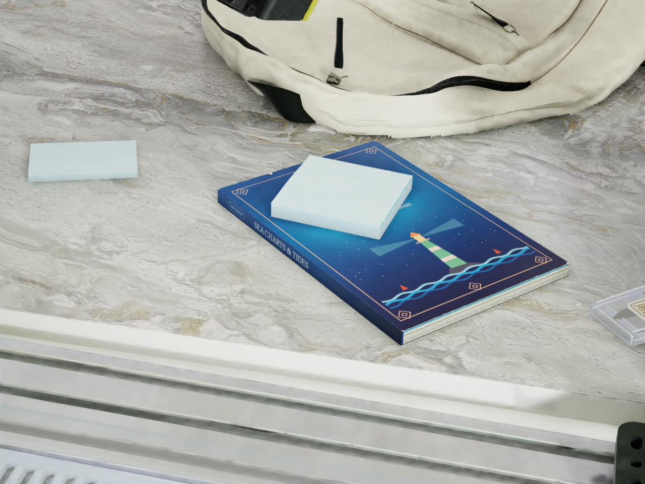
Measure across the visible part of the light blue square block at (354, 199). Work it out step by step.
Physical size ≈ 8.0 cm
Opposite edges: (284, 185), (399, 208)
Size in pixels = √((399 - 284)² + (208 - 185)²) = 117 px
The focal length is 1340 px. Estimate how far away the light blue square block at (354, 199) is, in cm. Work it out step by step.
Distance = focal length · physical size / size in pixels = 1340 · 8.0 / 117 = 91.6 cm
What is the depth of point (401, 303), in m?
0.818
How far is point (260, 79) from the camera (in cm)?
107.1
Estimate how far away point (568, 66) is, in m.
1.116
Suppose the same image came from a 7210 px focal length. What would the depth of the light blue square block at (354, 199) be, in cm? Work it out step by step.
Distance = focal length · physical size / size in pixels = 7210 · 8.0 / 117 = 493.0 cm
